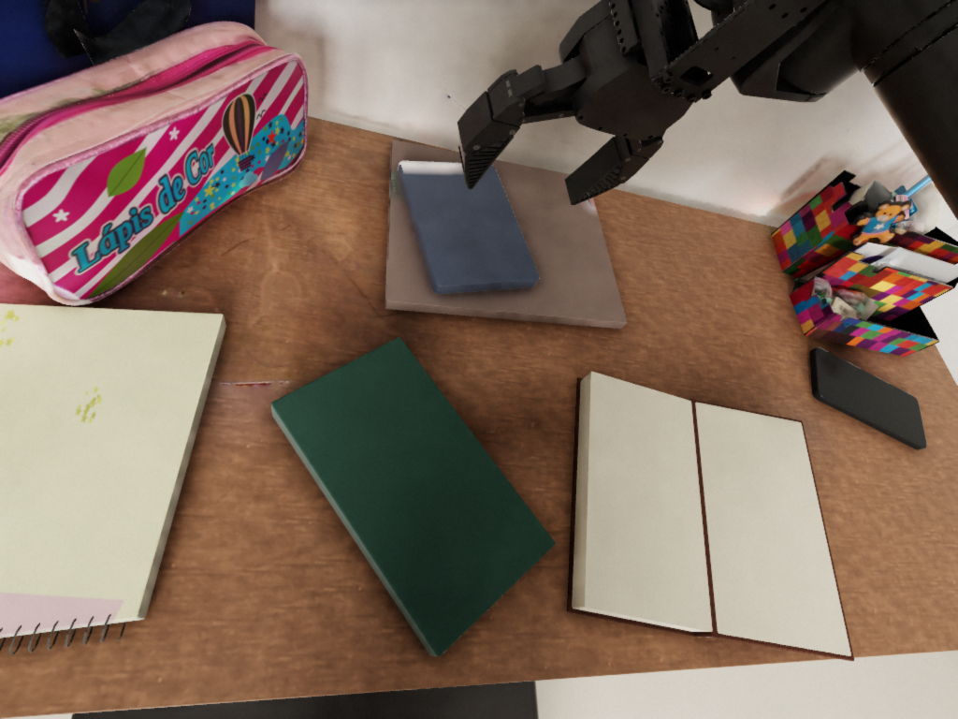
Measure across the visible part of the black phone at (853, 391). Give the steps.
Actual size ≈ 14.8 cm
Edge pixels: (810, 369), (923, 427)
Size in pixels = √((923 - 810)² + (427 - 369)²) = 127 px
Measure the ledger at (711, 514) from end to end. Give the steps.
Actual size ≈ 21.9 cm
Edge pixels: (571, 492), (826, 532)
Size in pixels = √((826 - 571)² + (532 - 492)²) = 258 px
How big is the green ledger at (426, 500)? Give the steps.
Actual size ≈ 19.4 cm
Edge pixels: (338, 367), (494, 602)
Size in pixels = √((494 - 338)² + (602 - 367)²) = 282 px
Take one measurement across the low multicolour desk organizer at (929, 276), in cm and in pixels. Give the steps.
Actual size ≈ 12.7 cm
Edge pixels: (861, 347), (883, 243)
Size in pixels = √((883 - 861)² + (347 - 243)²) = 106 px
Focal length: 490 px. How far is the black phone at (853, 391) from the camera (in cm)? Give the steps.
Depth = focal length × actual size / size in pixels = 490 × 14.8 / 127 = 57.1 cm
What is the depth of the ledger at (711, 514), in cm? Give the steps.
Depth = focal length × actual size / size in pixels = 490 × 21.9 / 258 = 41.6 cm
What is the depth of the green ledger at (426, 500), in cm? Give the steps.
Depth = focal length × actual size / size in pixels = 490 × 19.4 / 282 = 33.7 cm
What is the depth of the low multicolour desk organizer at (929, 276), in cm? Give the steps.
Depth = focal length × actual size / size in pixels = 490 × 12.7 / 106 = 58.7 cm
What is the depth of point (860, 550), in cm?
46.4
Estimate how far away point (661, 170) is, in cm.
62.5
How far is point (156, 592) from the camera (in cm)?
29.0
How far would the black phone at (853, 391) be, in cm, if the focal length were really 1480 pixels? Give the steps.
Depth = focal length × actual size / size in pixels = 1480 × 14.8 / 127 = 172.5 cm
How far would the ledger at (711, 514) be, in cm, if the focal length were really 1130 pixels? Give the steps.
Depth = focal length × actual size / size in pixels = 1130 × 21.9 / 258 = 95.9 cm
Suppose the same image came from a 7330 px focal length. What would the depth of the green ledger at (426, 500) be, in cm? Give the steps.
Depth = focal length × actual size / size in pixels = 7330 × 19.4 / 282 = 504.3 cm
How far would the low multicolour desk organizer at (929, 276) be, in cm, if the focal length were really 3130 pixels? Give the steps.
Depth = focal length × actual size / size in pixels = 3130 × 12.7 / 106 = 375.0 cm
